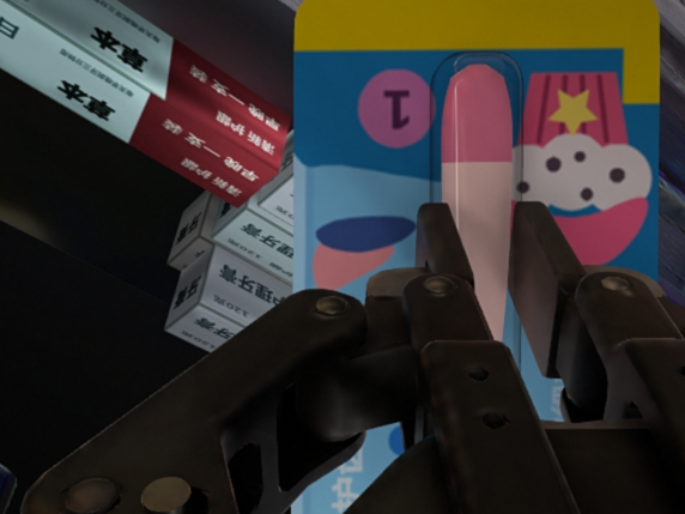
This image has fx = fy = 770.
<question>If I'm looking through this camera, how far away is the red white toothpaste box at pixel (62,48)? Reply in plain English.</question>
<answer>It's roughly 36.1cm from the lens.</answer>
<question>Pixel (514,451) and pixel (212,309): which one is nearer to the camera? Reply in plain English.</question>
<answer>Pixel (514,451) is closest.</answer>
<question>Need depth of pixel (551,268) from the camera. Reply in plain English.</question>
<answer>13.7cm from the camera.</answer>
